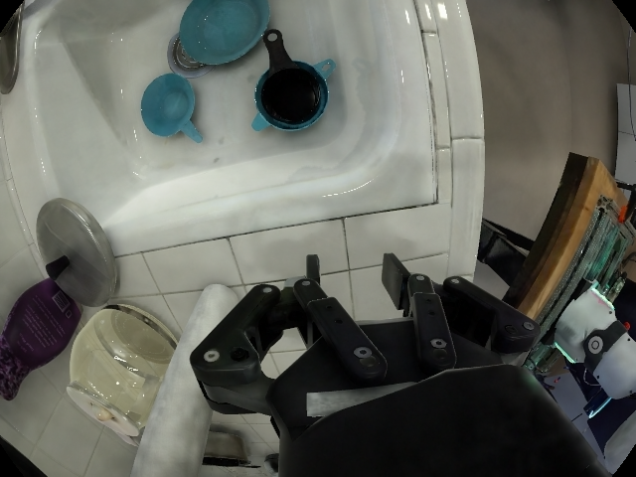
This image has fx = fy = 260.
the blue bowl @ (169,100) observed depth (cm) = 33.9
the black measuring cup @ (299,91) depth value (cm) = 34.6
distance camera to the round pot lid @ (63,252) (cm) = 21.3
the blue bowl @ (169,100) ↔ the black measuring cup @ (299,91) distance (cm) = 21.7
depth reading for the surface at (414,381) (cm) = 6.6
